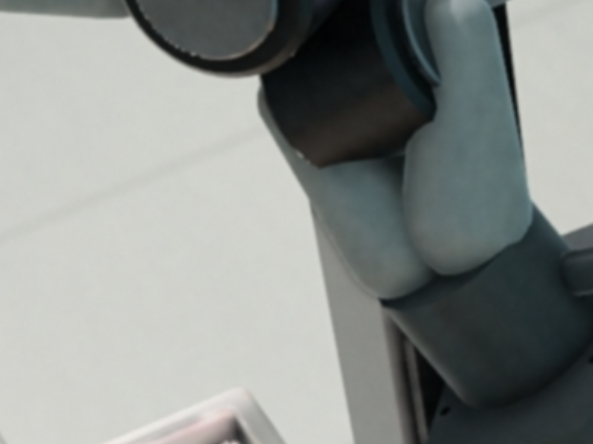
Query: does point (x=397, y=57) exceed 200 centimetres in distance from the camera
Result: No
Query: does point (x=509, y=184) exceed 100 centimetres in distance from the camera
Result: No
Query: does point (x=332, y=113) exceed 100 centimetres in distance from the camera
Result: No
Query: does point (x=186, y=12) exceed 100 centimetres in distance from the camera
Result: No
